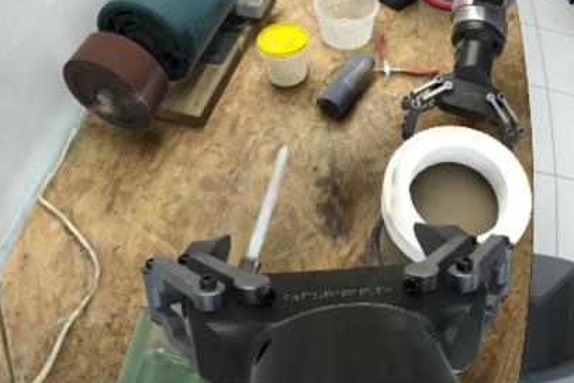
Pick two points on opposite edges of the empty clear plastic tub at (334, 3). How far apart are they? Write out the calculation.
Physical span ≈ 9.3 cm
Edges: (316, 16), (375, 16)
Span in the image = 375 - 316 = 59 px
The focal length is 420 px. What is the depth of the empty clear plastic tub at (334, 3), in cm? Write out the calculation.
Depth = focal length * physical span / span in the image = 420 * 9.3 / 59 = 66.2 cm
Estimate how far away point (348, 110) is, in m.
0.61
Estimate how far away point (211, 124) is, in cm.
61.7
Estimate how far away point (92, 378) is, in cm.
41.6
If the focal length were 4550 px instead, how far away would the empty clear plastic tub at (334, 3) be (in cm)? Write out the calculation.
Depth = focal length * physical span / span in the image = 4550 * 9.3 / 59 = 717.2 cm
